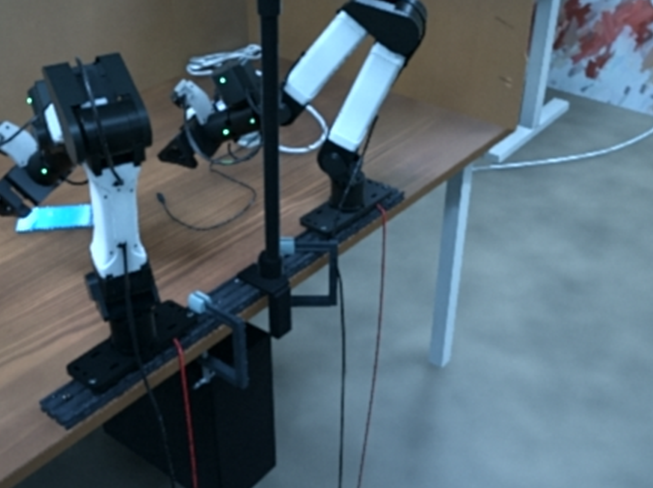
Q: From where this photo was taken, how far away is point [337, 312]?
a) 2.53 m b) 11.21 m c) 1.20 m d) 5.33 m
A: a
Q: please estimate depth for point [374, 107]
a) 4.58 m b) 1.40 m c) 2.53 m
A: b
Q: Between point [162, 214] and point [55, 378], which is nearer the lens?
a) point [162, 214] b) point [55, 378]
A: b
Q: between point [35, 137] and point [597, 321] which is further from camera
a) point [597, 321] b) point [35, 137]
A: a
